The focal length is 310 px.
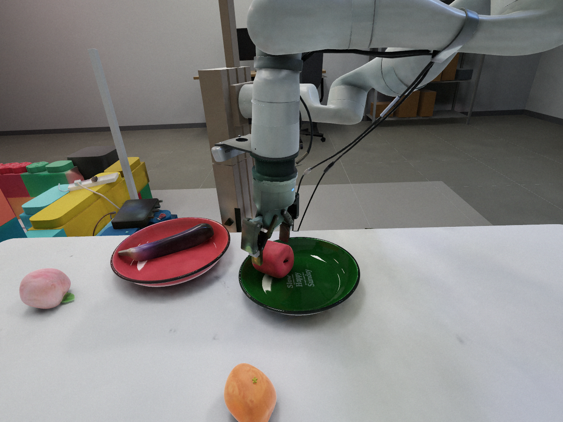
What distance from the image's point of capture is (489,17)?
346 mm

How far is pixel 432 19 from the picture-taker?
353mm

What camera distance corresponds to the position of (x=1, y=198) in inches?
42.26

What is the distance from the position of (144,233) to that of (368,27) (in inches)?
24.57

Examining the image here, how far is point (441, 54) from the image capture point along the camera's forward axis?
0.393m

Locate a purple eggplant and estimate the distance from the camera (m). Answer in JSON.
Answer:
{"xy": [147, 250], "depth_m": 0.655}

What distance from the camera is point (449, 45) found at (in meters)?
0.374

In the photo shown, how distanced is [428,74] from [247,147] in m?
0.330

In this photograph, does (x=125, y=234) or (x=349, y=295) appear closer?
(x=349, y=295)

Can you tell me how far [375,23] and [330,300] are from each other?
419 mm

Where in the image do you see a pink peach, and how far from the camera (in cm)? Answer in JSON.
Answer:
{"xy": [42, 281], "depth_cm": 53.6}

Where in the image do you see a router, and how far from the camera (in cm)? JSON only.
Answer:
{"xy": [144, 208], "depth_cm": 132.3}

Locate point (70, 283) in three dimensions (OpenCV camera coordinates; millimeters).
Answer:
(-406, 139, 588)

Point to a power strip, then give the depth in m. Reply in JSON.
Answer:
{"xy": [97, 180], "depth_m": 1.673}

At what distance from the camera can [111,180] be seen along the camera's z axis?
1691 millimetres

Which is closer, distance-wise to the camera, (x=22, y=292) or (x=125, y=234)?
(x=22, y=292)

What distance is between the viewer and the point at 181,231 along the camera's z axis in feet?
2.501

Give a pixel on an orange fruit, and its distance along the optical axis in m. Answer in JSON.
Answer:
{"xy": [250, 402], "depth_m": 0.345}

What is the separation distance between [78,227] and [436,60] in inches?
62.21

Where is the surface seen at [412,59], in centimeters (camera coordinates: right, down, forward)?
(21.6, -24.9, 50.3)

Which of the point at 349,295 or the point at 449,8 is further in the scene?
the point at 349,295

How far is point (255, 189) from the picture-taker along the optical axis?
0.497 meters
